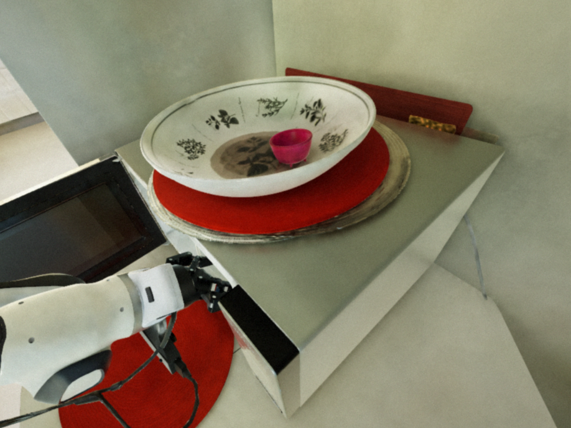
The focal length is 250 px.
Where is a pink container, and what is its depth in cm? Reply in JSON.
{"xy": [287, 142], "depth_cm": 38.1}
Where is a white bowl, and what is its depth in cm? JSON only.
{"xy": [201, 154], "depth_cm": 41.9}
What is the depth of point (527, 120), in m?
0.348
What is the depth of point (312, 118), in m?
0.433
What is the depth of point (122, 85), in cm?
53.3
